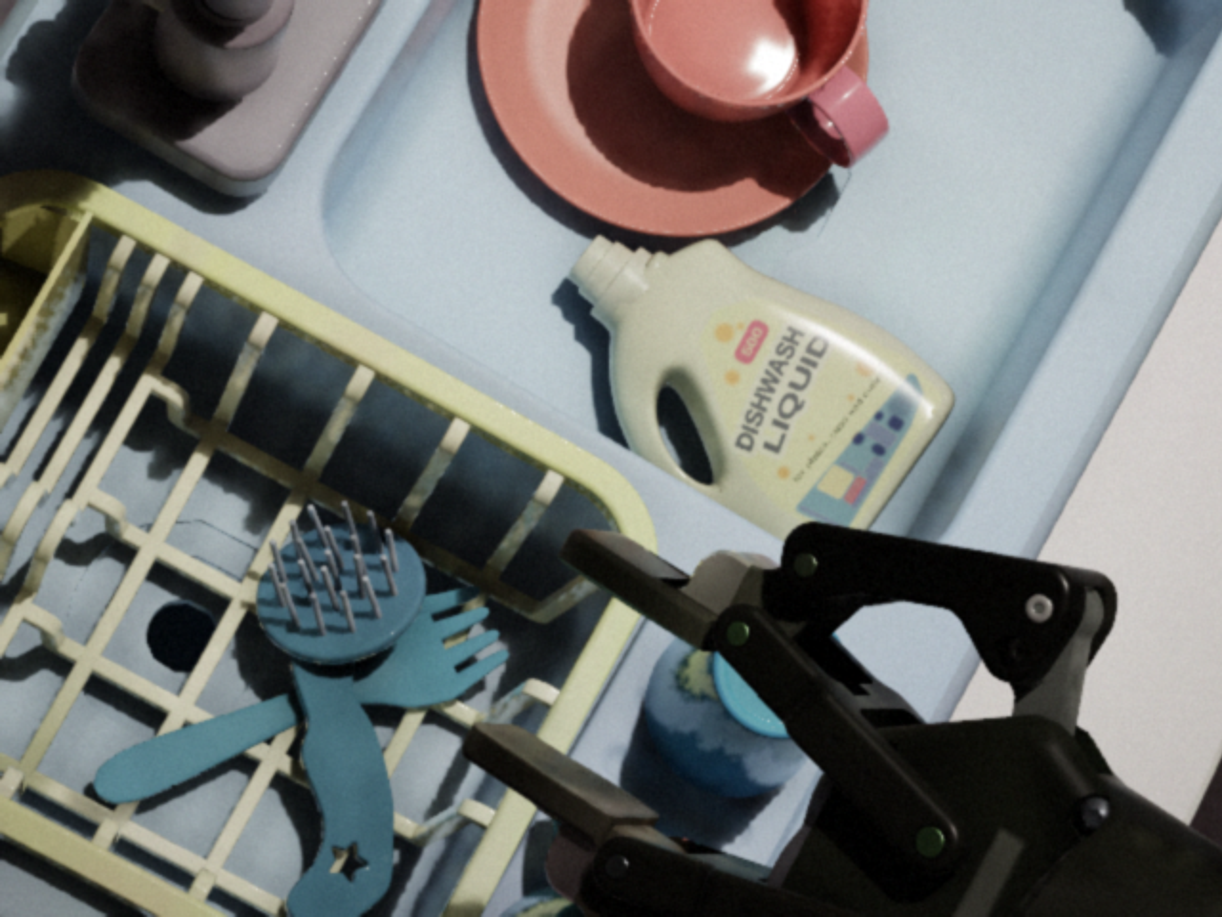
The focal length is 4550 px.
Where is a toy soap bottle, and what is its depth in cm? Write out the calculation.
Pixel: (837, 442)
Endpoints: (569, 278), (906, 478)
Size in the image = √((906 − 569)² + (478 − 278)²) = 392 px
Actual size ≈ 9.5 cm
Distance from the camera = focal length × actual size ÷ size in the image = 4550 × 9.5 ÷ 392 = 110.3 cm
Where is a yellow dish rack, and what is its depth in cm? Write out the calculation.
Pixel: (35, 232)
Endpoints: (55, 867), (353, 322)
Size in the image = √((353 − 55)² + (867 − 322)²) = 621 px
Actual size ≈ 14.0 cm
Distance from the camera = focal length × actual size ÷ size in the image = 4550 × 14.0 ÷ 621 = 102.6 cm
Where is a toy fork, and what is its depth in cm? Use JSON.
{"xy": [377, 682], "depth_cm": 107.4}
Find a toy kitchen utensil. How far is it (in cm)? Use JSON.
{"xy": [373, 595], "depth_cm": 105.7}
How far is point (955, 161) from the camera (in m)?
1.143
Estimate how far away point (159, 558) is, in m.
1.073
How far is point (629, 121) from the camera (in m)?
1.125
